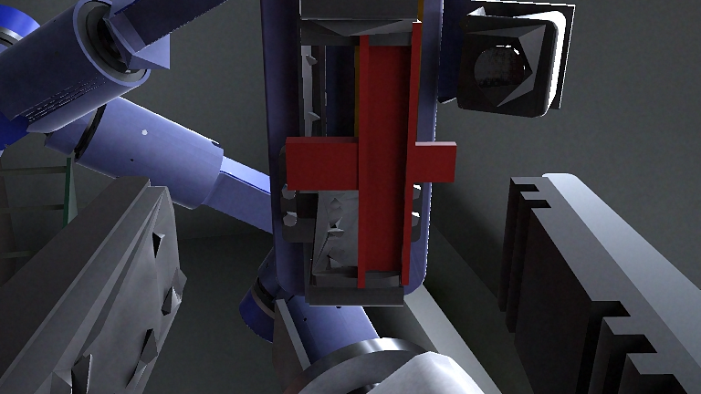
Roughly how far is the point at (272, 73) from the point at (563, 63) in the actual scene (mm)?
=> Roughly 76mm in a straight line.
Estimate depth: the point at (46, 38). (in mm)
=> Estimated at 402mm.
How far does the camera sit from the point at (391, 167) (mm)?
=> The camera is 95mm from the point at (391, 167).
Along the viewing direction, how far away is the point at (563, 63) (mm)?
=> 162mm.
Which is farther from the spot the photo was taken from, the point at (272, 73) or the point at (242, 210)?
=> Farther: the point at (242, 210)
